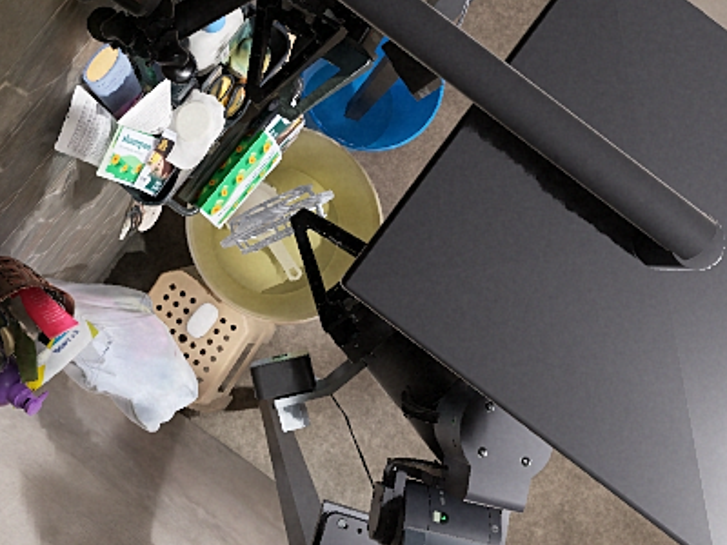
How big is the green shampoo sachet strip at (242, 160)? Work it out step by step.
Actual span ≈ 14.0 cm
Opposite edges: (200, 211), (267, 131)
Span in pixels = √((267 − 200)² + (211 − 131)²) = 104 px
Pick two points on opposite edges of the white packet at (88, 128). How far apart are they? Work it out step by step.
Actual span ≈ 6.6 cm
Opposite edges: (77, 157), (98, 103)
Span in pixels = √((98 − 77)² + (157 − 103)²) = 58 px
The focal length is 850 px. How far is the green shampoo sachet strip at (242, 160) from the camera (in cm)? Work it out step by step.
Depth = focal length × actual span / span in pixels = 850 × 14.0 / 104 = 114.4 cm
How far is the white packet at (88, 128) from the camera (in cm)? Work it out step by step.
Depth = focal length × actual span / span in pixels = 850 × 6.6 / 58 = 96.7 cm
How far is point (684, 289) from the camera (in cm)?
41.8
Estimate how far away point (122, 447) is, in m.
1.622
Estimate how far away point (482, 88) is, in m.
0.377
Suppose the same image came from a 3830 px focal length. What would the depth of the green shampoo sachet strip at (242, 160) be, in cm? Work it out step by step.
Depth = focal length × actual span / span in pixels = 3830 × 14.0 / 104 = 515.6 cm
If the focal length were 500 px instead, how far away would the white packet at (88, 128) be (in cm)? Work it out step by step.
Depth = focal length × actual span / span in pixels = 500 × 6.6 / 58 = 56.9 cm
